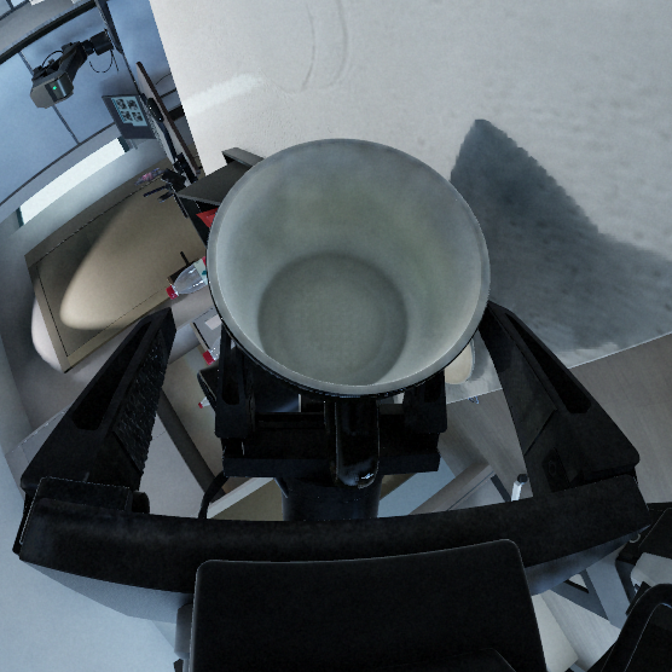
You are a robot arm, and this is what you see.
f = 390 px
When you look at this picture and think about how far things are from the camera, which would you say is nearer, the point at <585, 397> or the point at <458, 293>?
A) the point at <585, 397>
B) the point at <458, 293>
A) the point at <585, 397>
depth from camera for the cup at pixel <378, 284>
A) 9.6 cm
B) 19.6 cm
B) 19.6 cm
If you measured from the camera, would the point at <612, 381> or the point at <133, 394> be closer?
A) the point at <133, 394>
B) the point at <612, 381>
A) the point at <133, 394>
Depth of the point at <625, 305> from the viewer?
A) 11.1 cm
B) 20.6 cm
C) 70.8 cm
D) 38.2 cm
A) 11.1 cm
9.1 cm — is the point at <329, 302> closer than that to the camera?
A) Yes
B) No
B) No
The point at <133, 394> and the cup at pixel <378, 284>: distance?
A) 19.9 cm
B) 13.9 cm
B) 13.9 cm
Please tell me the depth of the point at <341, 202> as seen from the camera.
A) 27.0 cm
B) 15.6 cm
B) 15.6 cm
